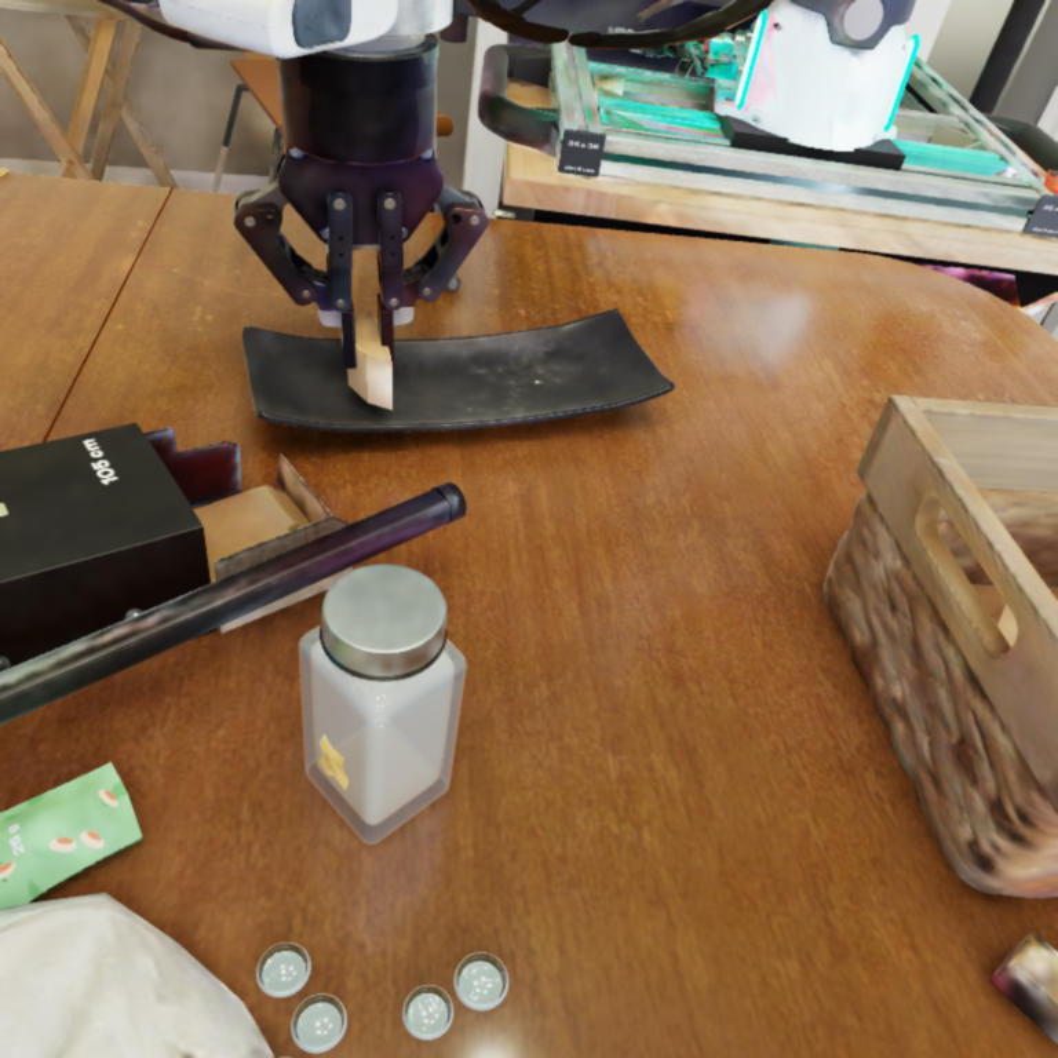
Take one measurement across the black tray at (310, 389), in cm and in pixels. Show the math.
Real size: about 25.7 cm
Edges: (249, 382), (654, 364)
Size in pixels = sqrt((654 - 249)^2 + (382 - 364)^2) = 405 px
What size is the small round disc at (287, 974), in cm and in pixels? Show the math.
Real size: about 1.7 cm
Edges: (265, 952), (301, 988)
Size in pixels = sqrt((301 - 265)^2 + (988 - 952)^2) = 51 px
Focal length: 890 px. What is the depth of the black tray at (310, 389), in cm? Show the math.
Distance = focal length * real size / size in pixels = 890 * 25.7 / 405 = 56.5 cm
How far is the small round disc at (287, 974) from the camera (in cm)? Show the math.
Distance = focal length * real size / size in pixels = 890 * 1.7 / 51 = 29.7 cm
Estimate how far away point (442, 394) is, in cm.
56.8
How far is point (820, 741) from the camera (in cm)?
41.0
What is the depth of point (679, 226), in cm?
85.1
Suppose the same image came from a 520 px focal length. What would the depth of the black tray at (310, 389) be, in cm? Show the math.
Distance = focal length * real size / size in pixels = 520 * 25.7 / 405 = 33.0 cm
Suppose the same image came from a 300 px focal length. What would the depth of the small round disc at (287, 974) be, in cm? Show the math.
Distance = focal length * real size / size in pixels = 300 * 1.7 / 51 = 10.0 cm
